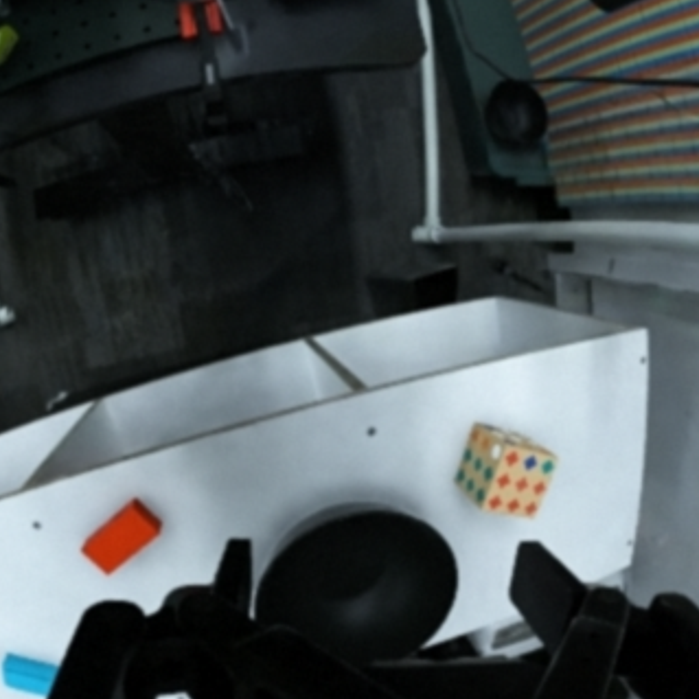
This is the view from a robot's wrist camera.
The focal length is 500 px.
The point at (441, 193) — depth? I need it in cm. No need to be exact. 125 cm
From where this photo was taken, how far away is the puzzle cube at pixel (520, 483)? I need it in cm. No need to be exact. 38 cm
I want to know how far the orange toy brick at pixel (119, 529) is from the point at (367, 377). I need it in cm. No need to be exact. 44 cm
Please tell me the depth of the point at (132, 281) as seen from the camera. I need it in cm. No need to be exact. 111 cm
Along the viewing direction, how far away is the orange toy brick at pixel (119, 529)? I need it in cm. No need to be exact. 34 cm
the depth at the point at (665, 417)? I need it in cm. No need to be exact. 107 cm
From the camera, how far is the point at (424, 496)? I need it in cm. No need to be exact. 42 cm
